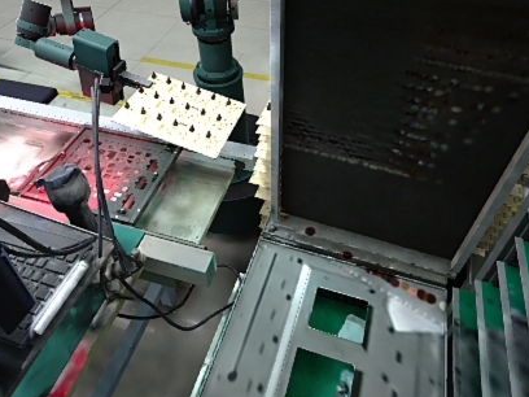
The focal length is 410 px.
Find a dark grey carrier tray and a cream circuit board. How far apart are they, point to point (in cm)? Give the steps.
Dark grey carrier tray: at (123, 140), depth: about 98.4 cm
Cream circuit board: at (147, 109), depth: about 80.2 cm
Gap in the image plane: about 12.3 cm
Depth gap = 98.4 - 80.2 = 18.2 cm
Total distance = sqrt(gap in the image plane^2 + depth gap^2) = sqrt(12.3^2 + 18.2^2) = 22.0 cm
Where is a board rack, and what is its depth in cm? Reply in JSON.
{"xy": [410, 86], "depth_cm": 54.7}
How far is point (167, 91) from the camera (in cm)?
84.8
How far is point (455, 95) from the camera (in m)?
0.533
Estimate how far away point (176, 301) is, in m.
1.466
